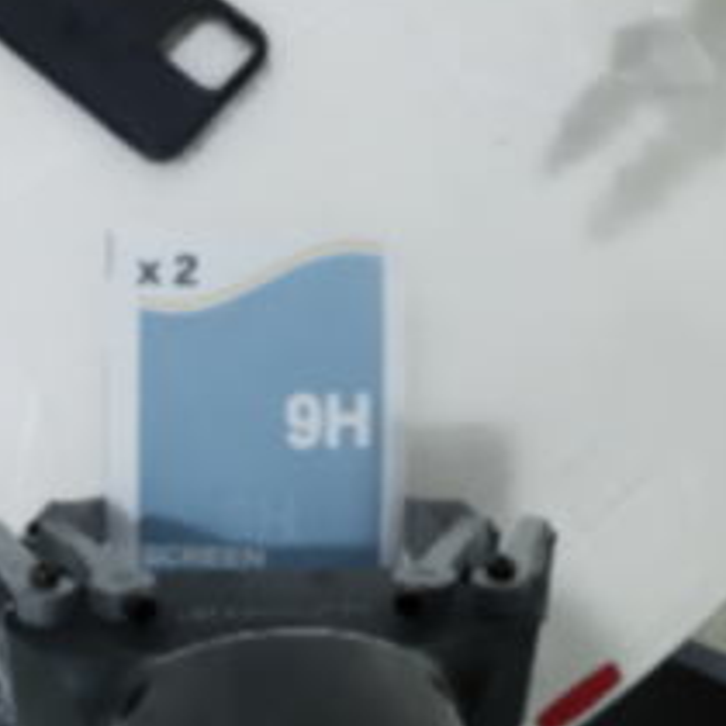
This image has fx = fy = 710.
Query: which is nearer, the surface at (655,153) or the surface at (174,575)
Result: The surface at (174,575) is closer to the camera.
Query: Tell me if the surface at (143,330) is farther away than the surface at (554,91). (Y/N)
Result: N
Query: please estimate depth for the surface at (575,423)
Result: I'd say 30.3 centimetres.
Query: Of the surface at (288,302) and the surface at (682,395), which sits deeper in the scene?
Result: The surface at (682,395) lies farther out.
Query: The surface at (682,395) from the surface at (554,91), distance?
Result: I'd say 15.1 centimetres.
